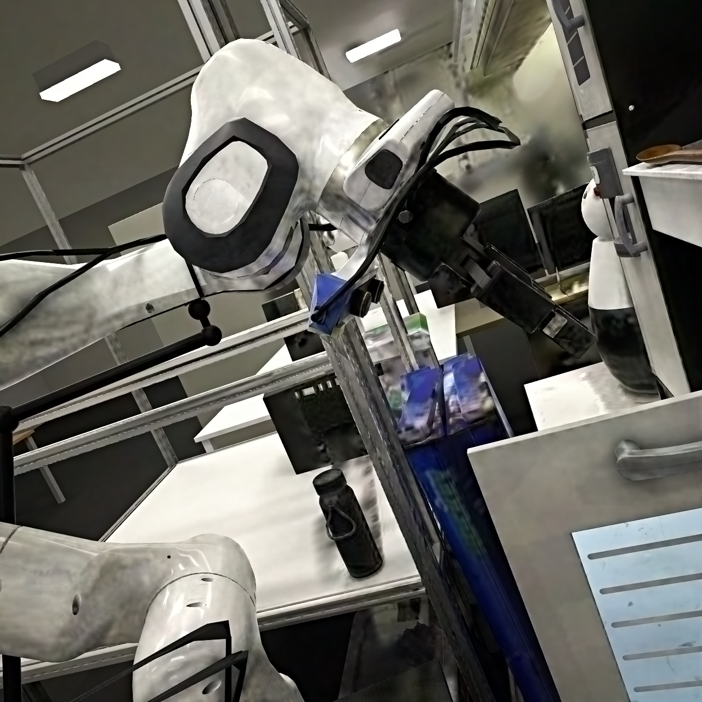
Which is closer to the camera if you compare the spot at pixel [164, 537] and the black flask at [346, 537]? The black flask at [346, 537]
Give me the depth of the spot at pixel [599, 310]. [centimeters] ~130 cm
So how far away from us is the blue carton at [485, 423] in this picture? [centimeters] ~122 cm
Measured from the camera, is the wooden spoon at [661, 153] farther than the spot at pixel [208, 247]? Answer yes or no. Yes
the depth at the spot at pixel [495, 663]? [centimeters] ~190 cm
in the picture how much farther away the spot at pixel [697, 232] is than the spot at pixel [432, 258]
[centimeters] ~25 cm
